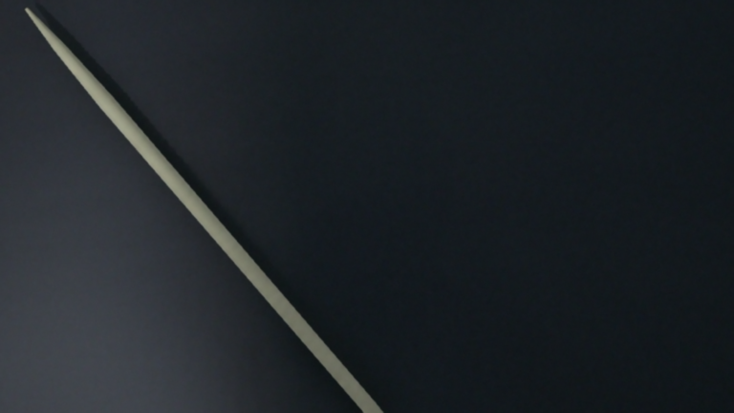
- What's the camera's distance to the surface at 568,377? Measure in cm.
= 8.6
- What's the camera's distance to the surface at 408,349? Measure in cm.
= 8.6
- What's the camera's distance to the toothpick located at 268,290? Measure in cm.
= 8.2
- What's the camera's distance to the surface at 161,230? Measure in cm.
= 8.3
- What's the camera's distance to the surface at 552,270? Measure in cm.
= 8.4
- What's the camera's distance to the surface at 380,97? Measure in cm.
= 8.0
